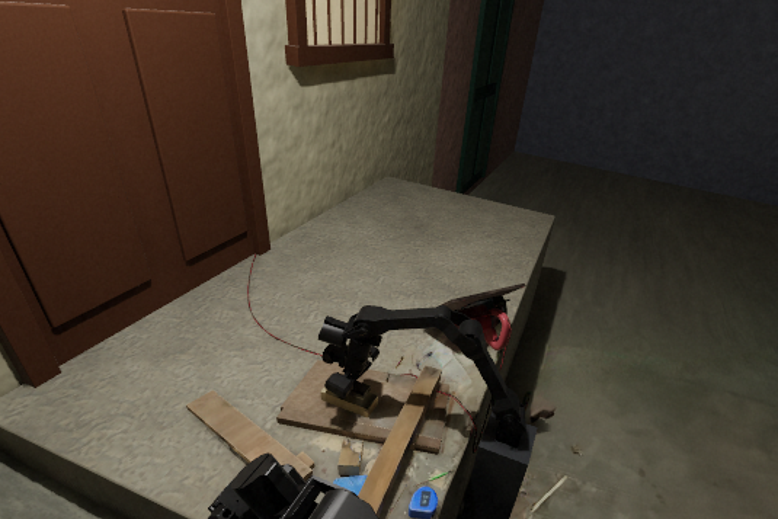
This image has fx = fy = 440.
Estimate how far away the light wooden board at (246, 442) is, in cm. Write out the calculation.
True span ≈ 8.6 cm
Endpoints: (238, 454), (258, 426)
Span in the image = √((258 - 238)² + (454 - 426)²) = 34 px
Distance from the camera = focal length · true span / span in the image = 440 · 8.6 / 34 = 111.3 cm
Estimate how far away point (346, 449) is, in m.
1.095
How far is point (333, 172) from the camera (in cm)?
234.4
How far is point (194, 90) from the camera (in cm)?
140.0
